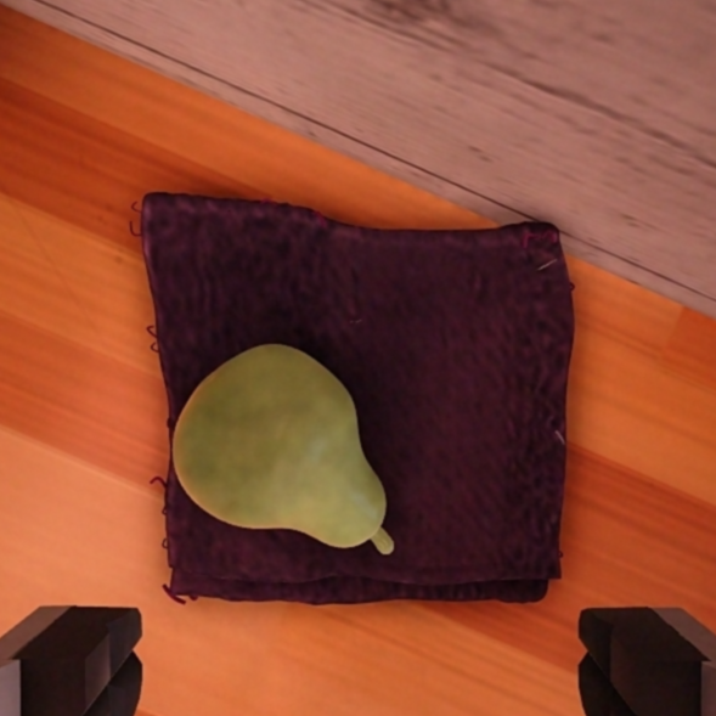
Operator: So how far away from us is the surface at x=73, y=618 in this picture in centimetres?
Robot: 8 cm
Operator: Pick the farther one: the pear at x=234, y=435 or the surface at x=402, y=147.
Robot: The surface at x=402, y=147
Operator: Figure out the depth difference between the surface at x=402, y=593 and the closer surface at x=609, y=663
Give it in centimetres.
Robot: 6 cm
